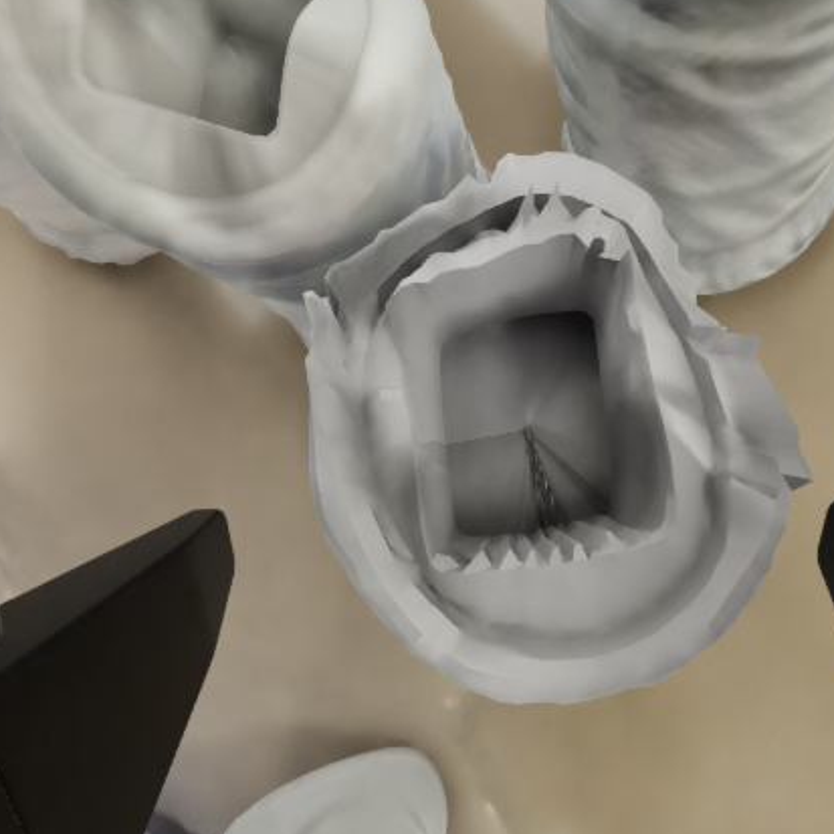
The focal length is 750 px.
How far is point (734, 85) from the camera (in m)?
0.124
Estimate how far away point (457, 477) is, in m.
0.111
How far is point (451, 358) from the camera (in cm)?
11.0
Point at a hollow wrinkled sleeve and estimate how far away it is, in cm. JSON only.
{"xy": [445, 473], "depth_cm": 10.7}
